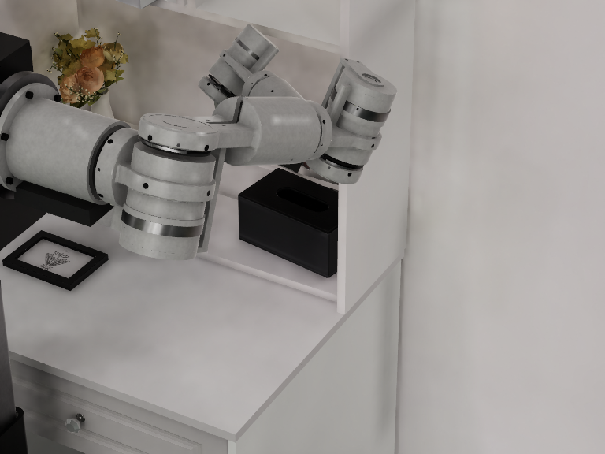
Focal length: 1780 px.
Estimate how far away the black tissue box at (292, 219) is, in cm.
326.0
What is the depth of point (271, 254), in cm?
322.3
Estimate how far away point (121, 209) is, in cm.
234.3
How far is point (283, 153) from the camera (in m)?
2.405
